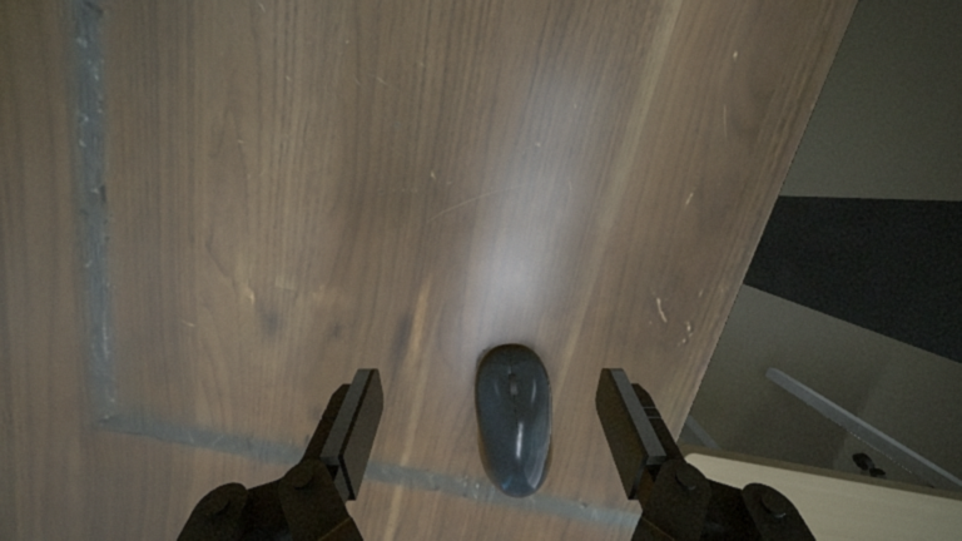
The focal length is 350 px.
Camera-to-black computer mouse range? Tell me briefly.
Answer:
Roughly 243 millimetres.
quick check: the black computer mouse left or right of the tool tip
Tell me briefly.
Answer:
For the black computer mouse, it's right.
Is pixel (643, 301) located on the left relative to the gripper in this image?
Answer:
No.
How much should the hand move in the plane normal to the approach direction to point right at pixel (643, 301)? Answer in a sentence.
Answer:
It's 118 millimetres to the right and 41 millimetres down in the gripper's frame.
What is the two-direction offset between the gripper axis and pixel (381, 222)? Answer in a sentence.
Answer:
It's 74 millimetres to the left and 17 millimetres up in the gripper's frame.
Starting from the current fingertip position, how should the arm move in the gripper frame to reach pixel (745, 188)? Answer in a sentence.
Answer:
181 millimetres to the right, 39 millimetres up and 137 millimetres forward to get there.
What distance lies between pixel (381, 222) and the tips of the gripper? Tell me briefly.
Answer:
approx 150 millimetres
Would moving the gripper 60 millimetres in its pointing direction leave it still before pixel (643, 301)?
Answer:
Yes.
